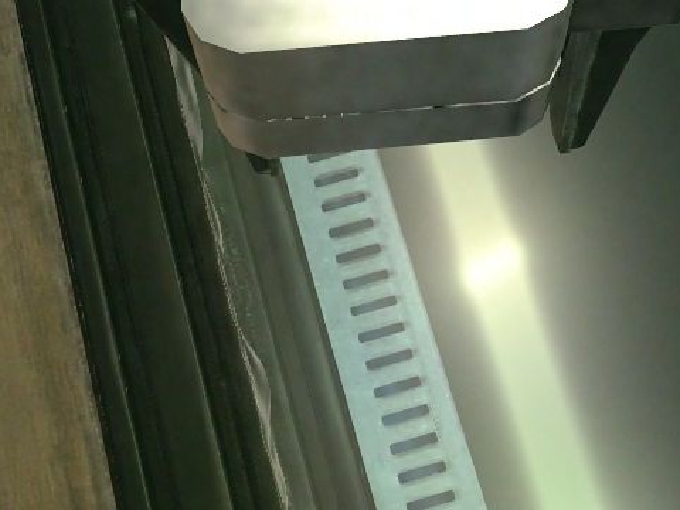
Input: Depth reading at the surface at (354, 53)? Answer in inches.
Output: Depth: 4.5 in.
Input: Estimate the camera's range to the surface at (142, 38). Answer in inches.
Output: Depth: 18.6 in.
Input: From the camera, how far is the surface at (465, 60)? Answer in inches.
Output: About 4.6 in from the camera.
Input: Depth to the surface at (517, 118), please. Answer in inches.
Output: 5.0 in.
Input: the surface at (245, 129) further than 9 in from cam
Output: nope
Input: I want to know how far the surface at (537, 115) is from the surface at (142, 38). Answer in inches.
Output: They're about 14.5 in apart.
